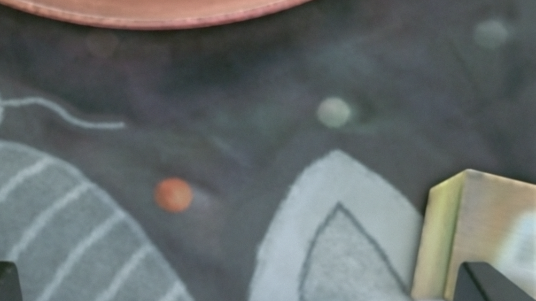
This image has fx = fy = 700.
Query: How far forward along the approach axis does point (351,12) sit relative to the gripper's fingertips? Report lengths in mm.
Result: About 92 mm.
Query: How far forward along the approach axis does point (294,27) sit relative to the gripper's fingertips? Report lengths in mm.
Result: About 88 mm.
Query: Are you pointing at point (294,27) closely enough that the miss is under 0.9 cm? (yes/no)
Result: No
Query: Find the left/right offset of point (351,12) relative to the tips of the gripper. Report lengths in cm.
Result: From here, 3.1 cm right.
